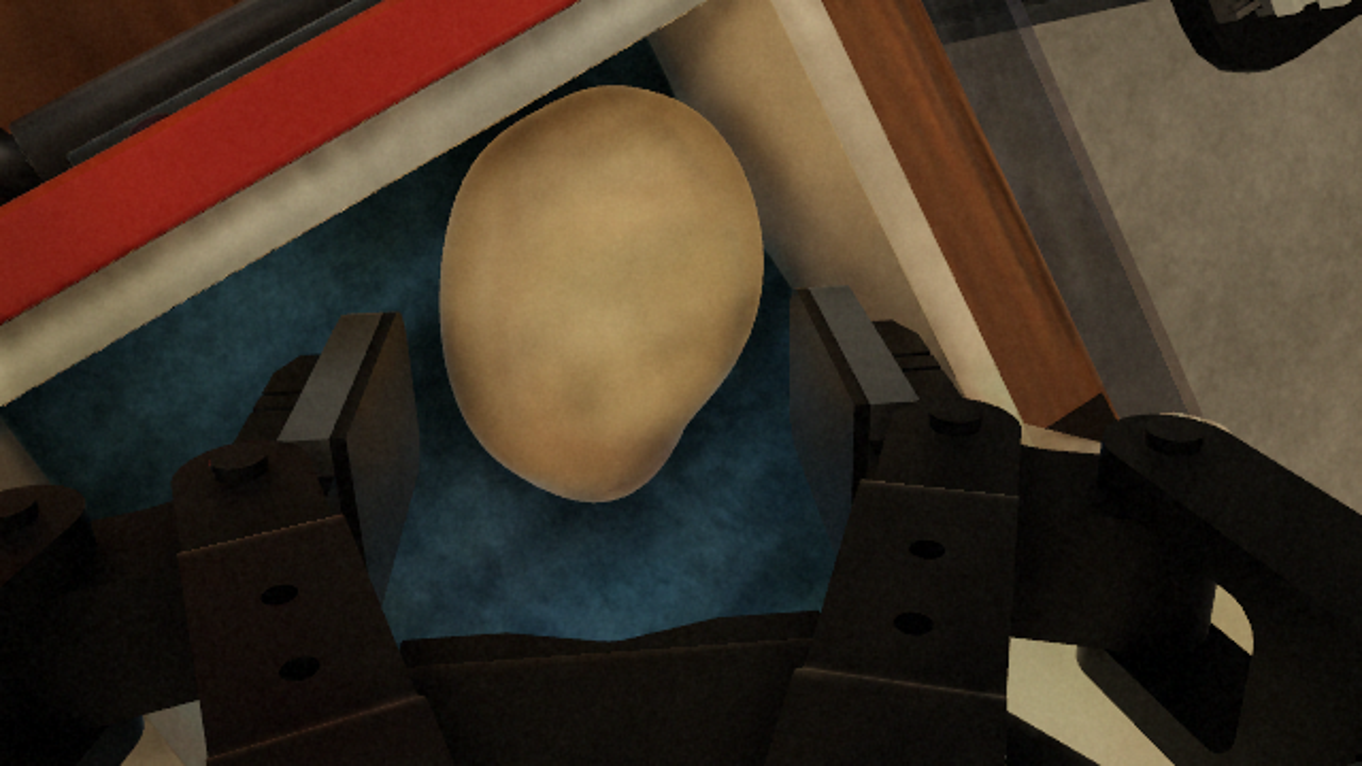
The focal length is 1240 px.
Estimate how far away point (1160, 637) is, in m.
0.113
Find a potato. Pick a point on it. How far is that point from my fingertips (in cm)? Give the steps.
Where the fingertips would meet: pixel (603, 383), depth ~ 15.5 cm
Potato: pixel (556, 269), depth ~ 15.0 cm
Forward = object depth - fingertip depth = 15.0 - 15.5 = -0.5 cm
Right of the fingertips ~ -0.5 cm
Down from the fingertips ~ -1.4 cm
Total distance = sqrt(forward**2 + right**2 + down**2) = sqrt((-0.5)**2 + (-0.5)**2 + (-1.4)**2) = 1.6 cm
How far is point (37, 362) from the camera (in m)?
0.123
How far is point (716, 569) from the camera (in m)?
0.179
